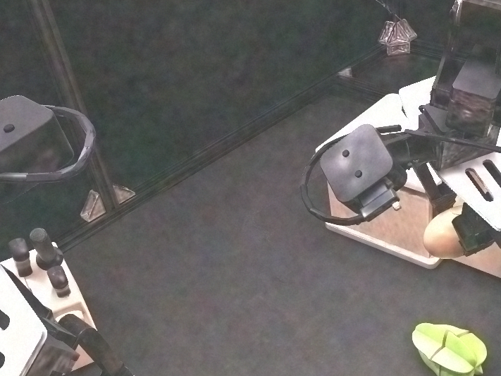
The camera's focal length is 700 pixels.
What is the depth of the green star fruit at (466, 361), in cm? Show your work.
Real size: about 3.9 cm
Endpoints: (443, 347), (482, 371)
Size in the image = sqrt((482 - 443)^2 + (371 - 347)^2) = 46 px
Depth = focal length * real size / size in the image = 700 * 3.9 / 46 = 59.3 cm
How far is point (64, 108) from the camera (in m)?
0.368
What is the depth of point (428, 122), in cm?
48.6
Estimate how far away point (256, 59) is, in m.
1.021
